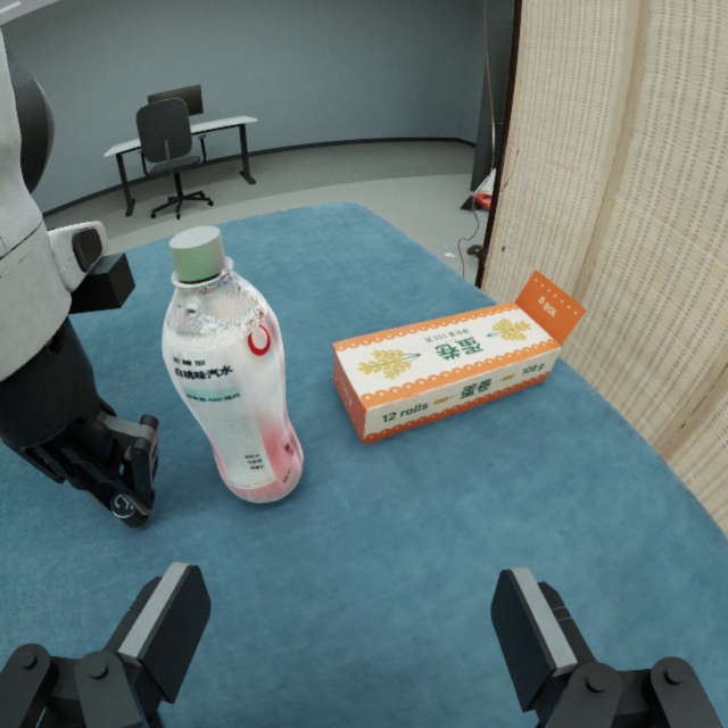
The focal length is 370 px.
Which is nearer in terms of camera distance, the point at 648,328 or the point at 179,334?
the point at 179,334

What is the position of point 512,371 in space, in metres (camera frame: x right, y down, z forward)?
(0.143, 0.007, 0.339)

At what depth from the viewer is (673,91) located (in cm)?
44.6

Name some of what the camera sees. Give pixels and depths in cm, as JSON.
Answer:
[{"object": "plastic bottle", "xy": [217, 312], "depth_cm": 16.2}, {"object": "orange snack box", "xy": [373, 374], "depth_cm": 32.0}]

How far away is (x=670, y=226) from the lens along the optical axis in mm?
592

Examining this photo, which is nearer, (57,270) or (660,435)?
(57,270)

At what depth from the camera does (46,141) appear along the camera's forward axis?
0.15 m

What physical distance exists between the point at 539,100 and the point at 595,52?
0.28 metres

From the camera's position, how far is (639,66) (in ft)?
1.62

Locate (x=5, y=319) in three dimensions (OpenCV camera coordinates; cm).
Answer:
(-14.4, -1.8, 10.0)

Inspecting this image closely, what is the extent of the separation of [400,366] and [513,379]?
11.9cm

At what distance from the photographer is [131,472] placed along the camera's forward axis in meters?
0.21

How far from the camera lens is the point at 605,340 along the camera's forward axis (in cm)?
86.7

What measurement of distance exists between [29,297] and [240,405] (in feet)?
0.39

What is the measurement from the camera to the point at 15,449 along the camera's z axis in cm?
17.5

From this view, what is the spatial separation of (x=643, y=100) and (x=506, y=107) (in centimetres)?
34.8

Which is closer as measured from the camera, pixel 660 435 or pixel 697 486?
pixel 697 486

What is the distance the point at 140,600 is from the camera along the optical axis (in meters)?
0.07
